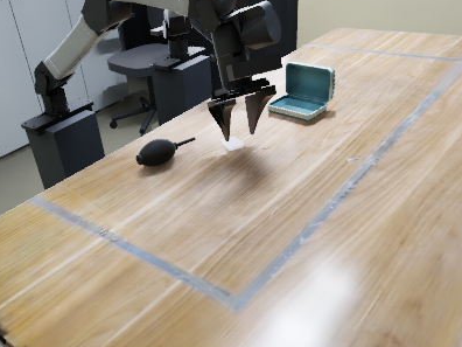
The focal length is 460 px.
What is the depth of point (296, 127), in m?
0.99
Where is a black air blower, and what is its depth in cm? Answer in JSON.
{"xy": [160, 155], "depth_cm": 89.6}
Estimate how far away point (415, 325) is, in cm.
53.1
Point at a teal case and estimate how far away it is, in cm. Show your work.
Position in the image: (314, 92)
Endpoints: (295, 119), (309, 64)
Size in pixels = √((309 - 295)² + (119 - 64)²) = 57 px
Real size ≈ 12.6 cm
Distance from the camera = focal length · real size / size in pixels = 460 · 12.6 / 57 = 101.7 cm
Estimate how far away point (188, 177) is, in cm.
87.8
